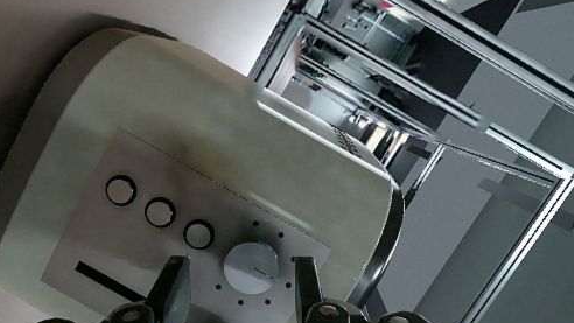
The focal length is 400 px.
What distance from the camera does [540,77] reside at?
798 mm

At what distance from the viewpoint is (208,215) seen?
17.0 cm

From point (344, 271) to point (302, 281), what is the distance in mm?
43

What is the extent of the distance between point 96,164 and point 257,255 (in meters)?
0.078

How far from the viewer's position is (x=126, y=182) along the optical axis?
166mm

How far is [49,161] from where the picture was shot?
168 mm

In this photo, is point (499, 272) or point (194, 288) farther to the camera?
point (499, 272)

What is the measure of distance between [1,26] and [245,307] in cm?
14.5

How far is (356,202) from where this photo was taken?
7.09 inches

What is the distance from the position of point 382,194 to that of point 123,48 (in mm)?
136

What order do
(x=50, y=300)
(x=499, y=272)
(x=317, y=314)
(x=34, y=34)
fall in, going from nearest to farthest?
(x=317, y=314) → (x=34, y=34) → (x=50, y=300) → (x=499, y=272)

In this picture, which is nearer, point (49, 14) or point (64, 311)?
point (49, 14)

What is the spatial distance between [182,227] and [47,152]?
6.6 centimetres

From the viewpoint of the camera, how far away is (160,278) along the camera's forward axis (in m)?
0.136

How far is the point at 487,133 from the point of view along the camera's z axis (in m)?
1.444

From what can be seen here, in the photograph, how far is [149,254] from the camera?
17.3cm

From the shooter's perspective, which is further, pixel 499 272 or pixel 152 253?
pixel 499 272

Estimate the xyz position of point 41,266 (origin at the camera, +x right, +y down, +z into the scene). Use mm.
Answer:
(-110, 47, 178)

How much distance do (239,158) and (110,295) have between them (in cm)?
8.4

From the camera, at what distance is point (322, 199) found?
0.578ft

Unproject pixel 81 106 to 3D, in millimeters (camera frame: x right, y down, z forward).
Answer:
(-87, -23, 165)

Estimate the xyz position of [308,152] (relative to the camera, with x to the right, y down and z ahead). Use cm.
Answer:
(1.0, -0.4, 18.6)

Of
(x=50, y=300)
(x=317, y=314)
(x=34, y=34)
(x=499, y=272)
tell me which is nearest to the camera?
(x=317, y=314)
